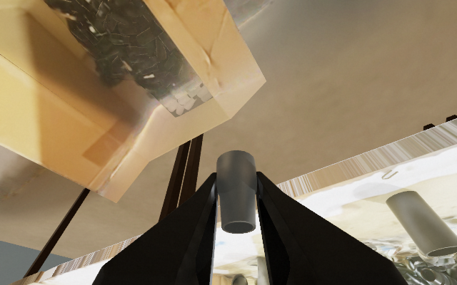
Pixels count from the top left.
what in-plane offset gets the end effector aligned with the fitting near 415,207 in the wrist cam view Right: 14 centimetres, then down: 3 centimetres
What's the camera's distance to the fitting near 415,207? Approximately 14 centimetres
